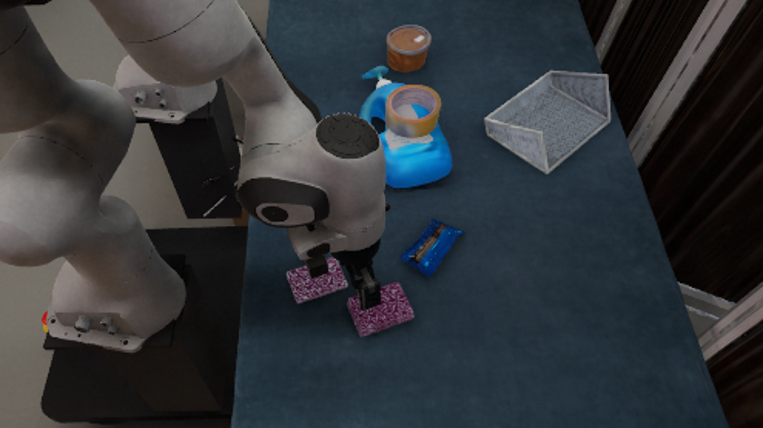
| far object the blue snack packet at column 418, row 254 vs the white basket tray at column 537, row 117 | white basket tray |
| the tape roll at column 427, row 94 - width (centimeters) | 9.5 |
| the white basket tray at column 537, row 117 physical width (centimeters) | 22.6 |
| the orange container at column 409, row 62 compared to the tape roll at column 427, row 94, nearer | tape roll |
